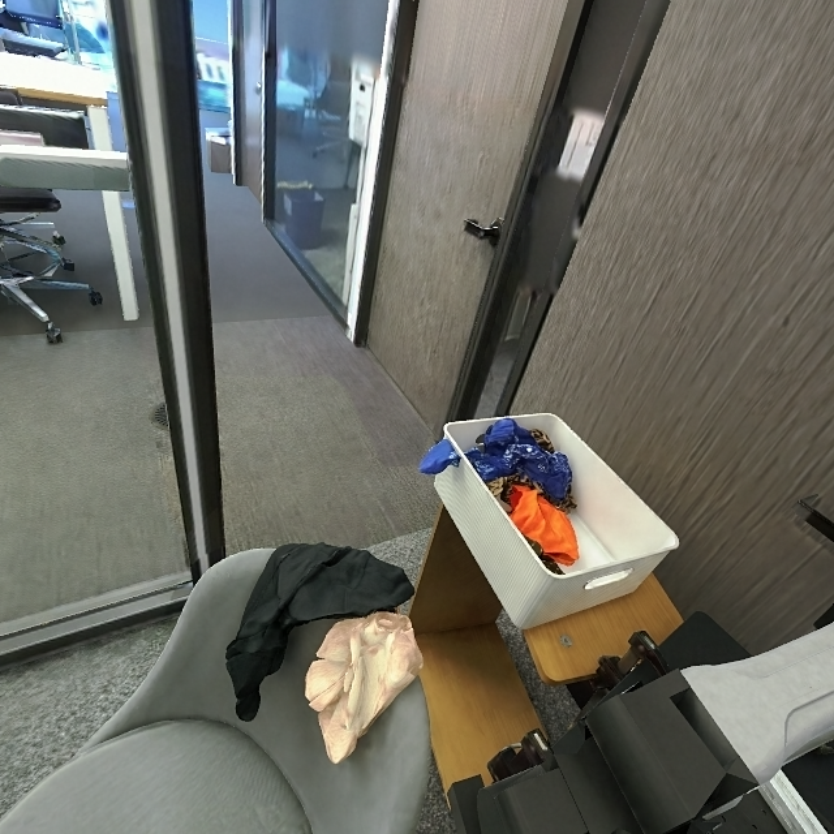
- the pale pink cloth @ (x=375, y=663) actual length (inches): 7.0
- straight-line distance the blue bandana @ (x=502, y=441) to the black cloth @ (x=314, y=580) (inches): 20.7
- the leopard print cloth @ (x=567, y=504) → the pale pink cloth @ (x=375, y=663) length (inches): 23.2
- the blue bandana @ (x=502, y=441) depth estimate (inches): 40.1
